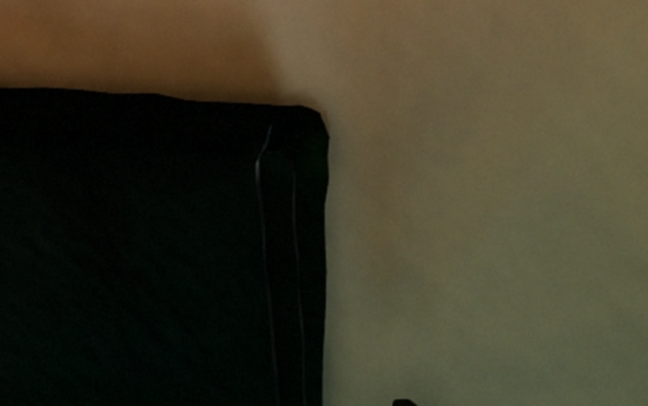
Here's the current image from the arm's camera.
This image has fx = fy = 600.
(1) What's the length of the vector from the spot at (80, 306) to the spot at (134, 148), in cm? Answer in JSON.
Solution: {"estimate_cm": 3.5}
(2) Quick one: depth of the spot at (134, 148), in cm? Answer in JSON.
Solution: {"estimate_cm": 9.4}
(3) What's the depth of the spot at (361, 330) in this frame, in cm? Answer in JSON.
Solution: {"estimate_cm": 11.4}
